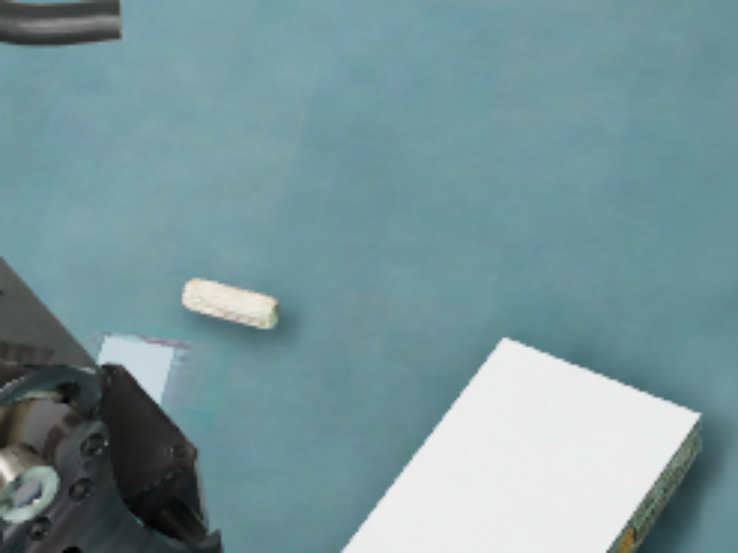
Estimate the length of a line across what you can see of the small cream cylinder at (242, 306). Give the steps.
Real size ~ 2.4 cm
Endpoints: (185, 292), (277, 315)
Size in pixels = sqrt((277 - 185)**2 + (315 - 292)**2) = 95 px
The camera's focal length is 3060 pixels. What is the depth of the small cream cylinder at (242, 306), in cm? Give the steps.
Depth = focal length * real size / size in pixels = 3060 * 2.4 / 95 = 77.3 cm
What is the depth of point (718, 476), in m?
0.709
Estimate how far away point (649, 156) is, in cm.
78.5
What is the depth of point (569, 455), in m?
0.703
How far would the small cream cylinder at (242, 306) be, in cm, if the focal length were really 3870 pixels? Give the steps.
Depth = focal length * real size / size in pixels = 3870 * 2.4 / 95 = 97.8 cm
